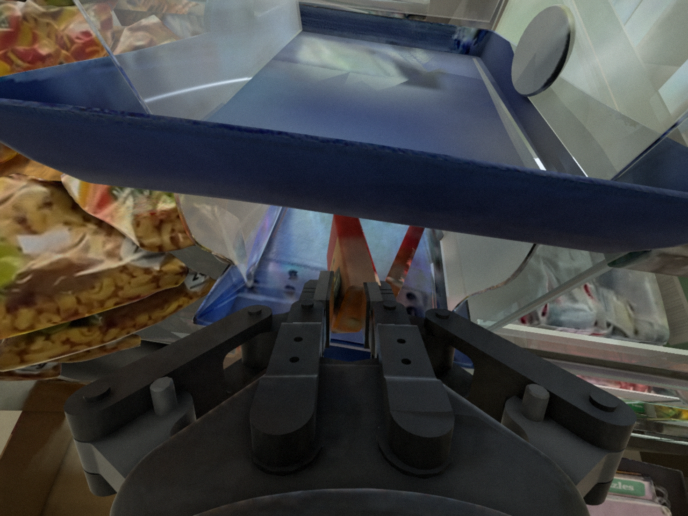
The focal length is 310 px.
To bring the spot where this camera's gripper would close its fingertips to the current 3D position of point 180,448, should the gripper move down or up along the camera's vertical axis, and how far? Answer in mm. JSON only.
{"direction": "down", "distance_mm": 19}

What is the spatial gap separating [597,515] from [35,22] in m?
0.721

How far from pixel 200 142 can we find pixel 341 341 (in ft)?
0.428

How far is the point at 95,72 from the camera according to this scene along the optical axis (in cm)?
8.2

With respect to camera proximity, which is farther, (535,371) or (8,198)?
(8,198)

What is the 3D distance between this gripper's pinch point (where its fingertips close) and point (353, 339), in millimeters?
56

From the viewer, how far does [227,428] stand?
0.064 metres

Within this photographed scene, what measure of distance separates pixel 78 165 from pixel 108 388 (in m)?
0.052

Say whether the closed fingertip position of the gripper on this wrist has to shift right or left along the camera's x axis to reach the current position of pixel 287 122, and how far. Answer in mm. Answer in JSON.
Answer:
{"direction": "left", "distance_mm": 26}

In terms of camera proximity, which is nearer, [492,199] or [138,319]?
[492,199]

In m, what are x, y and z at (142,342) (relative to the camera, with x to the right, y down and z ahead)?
(-0.339, 0.142, 0.520)

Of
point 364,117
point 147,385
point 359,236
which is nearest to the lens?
point 147,385

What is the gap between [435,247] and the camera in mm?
264

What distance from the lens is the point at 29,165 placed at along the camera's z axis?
0.771ft

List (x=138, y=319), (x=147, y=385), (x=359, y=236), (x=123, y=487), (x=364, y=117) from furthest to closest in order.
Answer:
(x=138, y=319) > (x=359, y=236) > (x=364, y=117) > (x=147, y=385) > (x=123, y=487)

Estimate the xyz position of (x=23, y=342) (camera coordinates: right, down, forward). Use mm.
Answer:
(-188, 50, 182)

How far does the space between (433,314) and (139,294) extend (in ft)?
0.604

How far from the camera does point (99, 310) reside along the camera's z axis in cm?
18.6

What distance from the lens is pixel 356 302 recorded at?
146 mm

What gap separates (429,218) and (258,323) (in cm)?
6.5

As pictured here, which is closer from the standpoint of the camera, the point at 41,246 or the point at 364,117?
the point at 364,117

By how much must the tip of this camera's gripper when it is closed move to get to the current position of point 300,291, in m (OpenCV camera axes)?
(-0.033, 0.006, 0.067)

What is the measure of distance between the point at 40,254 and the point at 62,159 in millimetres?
155

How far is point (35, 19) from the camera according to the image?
0.924 feet

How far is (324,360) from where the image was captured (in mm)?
88

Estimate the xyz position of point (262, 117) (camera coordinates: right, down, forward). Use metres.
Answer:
(-0.035, -0.060, 0.134)

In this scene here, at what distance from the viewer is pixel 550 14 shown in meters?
0.137
